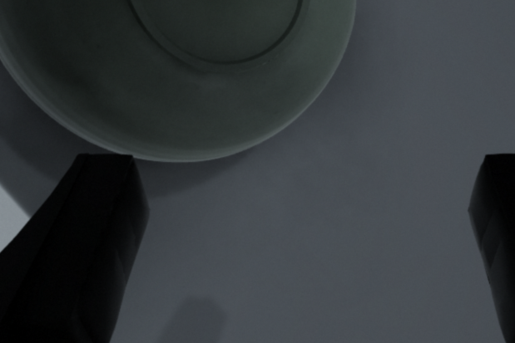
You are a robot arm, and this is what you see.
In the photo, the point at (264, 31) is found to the left of the gripper.
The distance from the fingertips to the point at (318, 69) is 59 millimetres.
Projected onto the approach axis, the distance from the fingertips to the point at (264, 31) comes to 48 millimetres.
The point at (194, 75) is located 48 millimetres from the end effector's fingertips.
